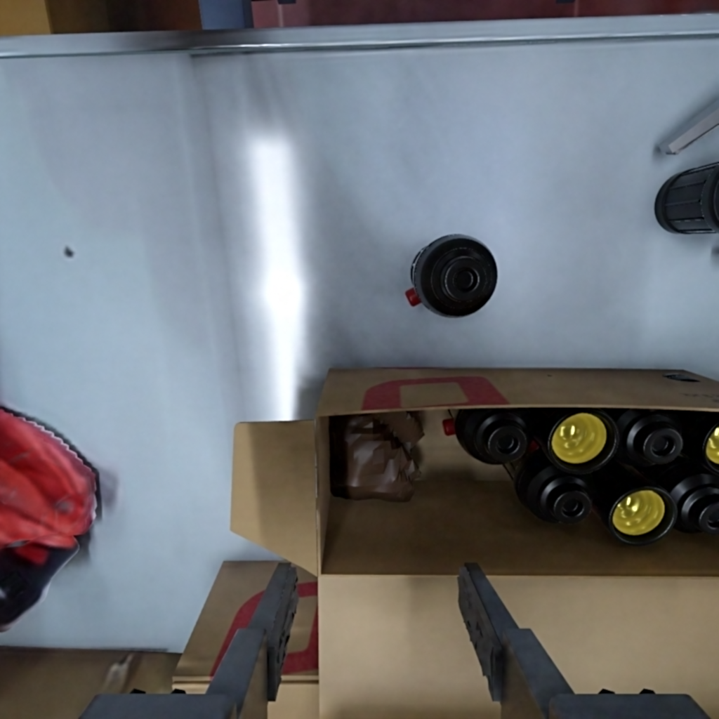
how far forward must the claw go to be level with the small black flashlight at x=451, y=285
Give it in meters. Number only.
0.047

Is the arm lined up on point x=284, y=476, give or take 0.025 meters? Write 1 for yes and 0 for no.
0

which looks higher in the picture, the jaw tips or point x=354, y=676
the jaw tips

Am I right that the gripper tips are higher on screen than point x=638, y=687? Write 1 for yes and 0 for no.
1

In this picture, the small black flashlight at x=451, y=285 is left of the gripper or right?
right

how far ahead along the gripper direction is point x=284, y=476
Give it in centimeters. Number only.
4.3

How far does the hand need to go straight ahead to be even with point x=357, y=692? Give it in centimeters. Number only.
5.6

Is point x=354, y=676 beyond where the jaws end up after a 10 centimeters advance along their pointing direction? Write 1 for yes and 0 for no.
0

